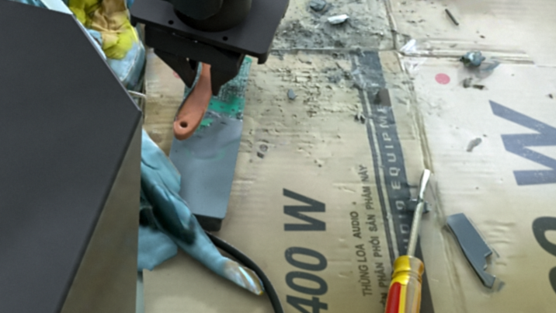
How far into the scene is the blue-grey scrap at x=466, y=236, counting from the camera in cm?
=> About 101.4 cm from the camera.
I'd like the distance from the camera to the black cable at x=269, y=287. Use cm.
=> 96.1 cm from the camera.
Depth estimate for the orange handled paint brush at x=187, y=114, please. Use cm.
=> That's 99.7 cm.
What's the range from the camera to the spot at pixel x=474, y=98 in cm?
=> Around 111.5 cm.
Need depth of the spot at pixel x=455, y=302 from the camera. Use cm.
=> Roughly 97.8 cm from the viewpoint.
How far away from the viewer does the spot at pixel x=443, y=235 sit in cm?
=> I'd say 101.7 cm.
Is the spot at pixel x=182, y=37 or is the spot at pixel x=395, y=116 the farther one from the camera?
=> The spot at pixel x=395, y=116 lies farther out.
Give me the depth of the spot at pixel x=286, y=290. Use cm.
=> That's 96.9 cm.
